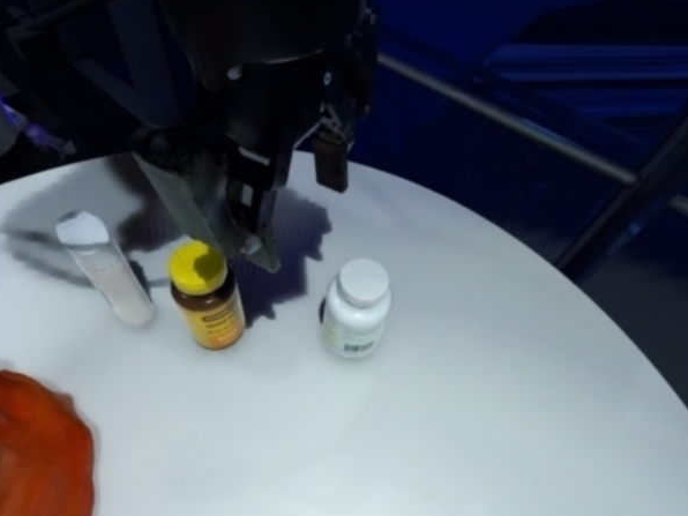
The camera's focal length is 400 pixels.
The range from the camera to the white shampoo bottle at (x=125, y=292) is 31.8 centimetres.
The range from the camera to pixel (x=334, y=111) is 19.5 centimetres.
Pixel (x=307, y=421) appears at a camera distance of 33.1 centimetres.
